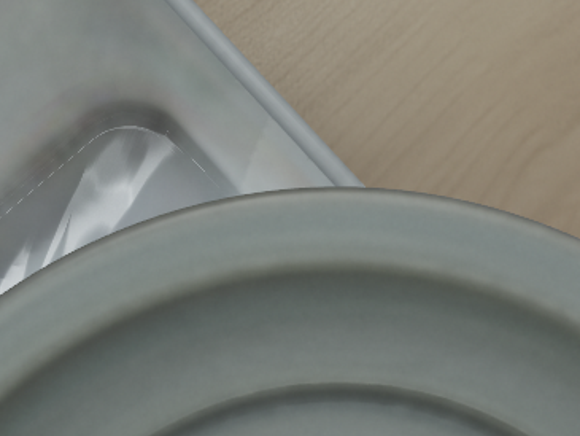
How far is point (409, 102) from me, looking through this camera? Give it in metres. ~0.289 metres
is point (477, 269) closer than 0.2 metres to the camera yep
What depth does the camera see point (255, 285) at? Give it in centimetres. ~8.0 centimetres
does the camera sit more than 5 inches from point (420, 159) yep
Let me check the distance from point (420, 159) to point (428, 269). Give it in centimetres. ~21.0 centimetres
